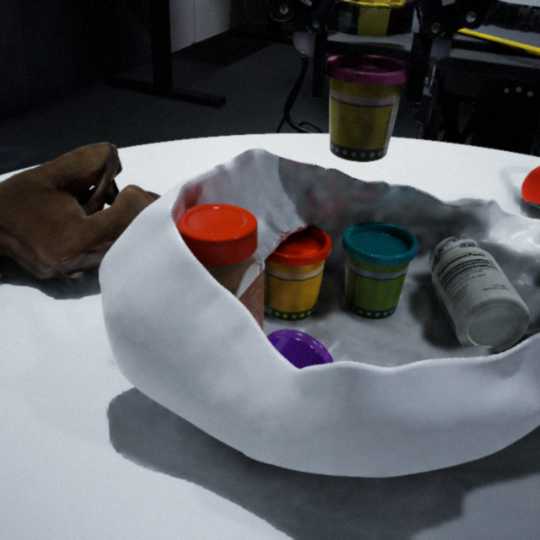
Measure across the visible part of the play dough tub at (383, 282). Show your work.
True span: about 3.9 cm
Edges: (345, 284), (401, 292)
Span in pixels = sqrt((401 - 345)^2 + (292 - 284)^2) = 57 px
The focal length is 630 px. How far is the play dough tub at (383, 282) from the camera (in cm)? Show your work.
Depth = focal length * true span / span in pixels = 630 * 3.9 / 57 = 43.1 cm
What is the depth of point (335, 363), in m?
0.26
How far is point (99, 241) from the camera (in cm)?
44.4
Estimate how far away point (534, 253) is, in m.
0.47
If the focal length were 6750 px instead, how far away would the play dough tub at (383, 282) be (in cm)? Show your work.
Depth = focal length * true span / span in pixels = 6750 * 3.9 / 57 = 461.8 cm
